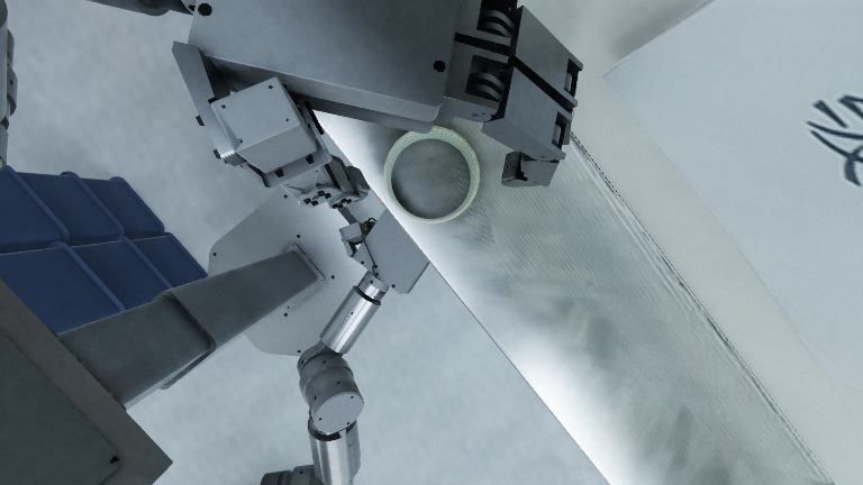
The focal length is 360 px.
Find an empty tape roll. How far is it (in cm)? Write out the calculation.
Pixel: (411, 135)
Edge pixels: (384, 174), (479, 174)
Size in pixels = 479 - 384 = 95 px
Real size ~ 8.2 cm
Distance from the camera = focal length * real size / size in pixels = 360 * 8.2 / 95 = 31.1 cm
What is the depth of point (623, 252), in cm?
35.7
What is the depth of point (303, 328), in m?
1.302
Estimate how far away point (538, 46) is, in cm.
17.5
